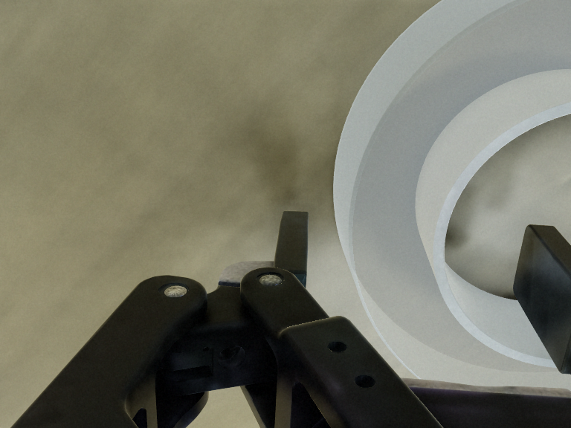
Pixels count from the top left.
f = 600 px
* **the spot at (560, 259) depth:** 140 mm
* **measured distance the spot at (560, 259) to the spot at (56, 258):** 150 mm
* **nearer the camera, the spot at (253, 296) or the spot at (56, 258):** The spot at (253, 296)
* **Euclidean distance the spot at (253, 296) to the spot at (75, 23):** 99 mm
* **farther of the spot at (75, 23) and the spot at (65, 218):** The spot at (65, 218)
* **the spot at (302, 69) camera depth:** 168 mm
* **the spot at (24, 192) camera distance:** 188 mm
